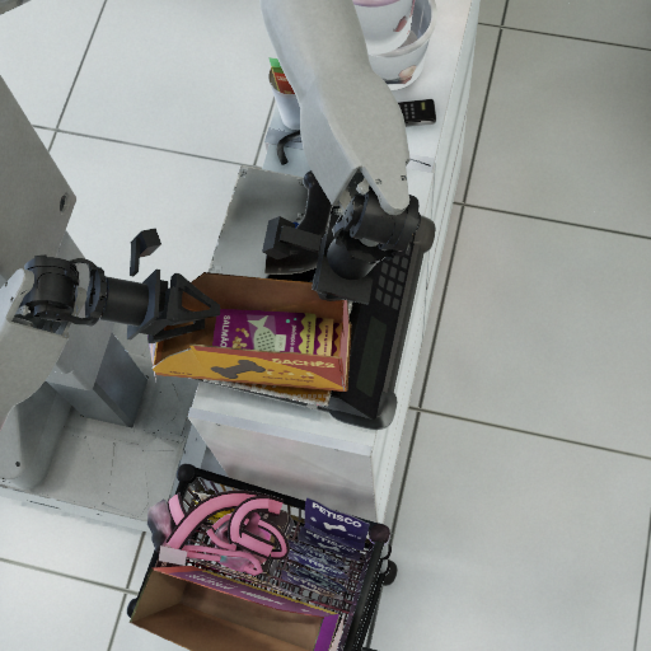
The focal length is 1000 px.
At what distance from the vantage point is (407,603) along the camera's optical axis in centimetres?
225.9

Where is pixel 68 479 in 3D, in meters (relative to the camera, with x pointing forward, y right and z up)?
(2.147, -0.553, -0.332)

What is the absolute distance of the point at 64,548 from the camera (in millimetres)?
2351

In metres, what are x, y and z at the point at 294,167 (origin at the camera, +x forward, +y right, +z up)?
(1.672, -0.052, 0.265)

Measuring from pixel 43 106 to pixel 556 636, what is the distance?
1.930 m

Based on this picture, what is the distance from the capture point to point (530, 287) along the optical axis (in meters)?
2.513

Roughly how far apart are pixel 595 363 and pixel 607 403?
0.105 meters

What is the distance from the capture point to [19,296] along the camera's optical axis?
121.7 cm

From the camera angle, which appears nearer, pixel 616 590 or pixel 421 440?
pixel 616 590

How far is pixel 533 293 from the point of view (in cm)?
250.8

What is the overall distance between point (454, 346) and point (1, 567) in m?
1.202

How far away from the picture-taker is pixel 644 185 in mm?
2595

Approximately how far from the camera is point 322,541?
1.768 metres

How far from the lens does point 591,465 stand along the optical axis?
2.343 metres

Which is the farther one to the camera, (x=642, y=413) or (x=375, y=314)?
(x=642, y=413)

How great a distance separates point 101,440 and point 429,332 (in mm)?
842

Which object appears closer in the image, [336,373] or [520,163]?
[336,373]

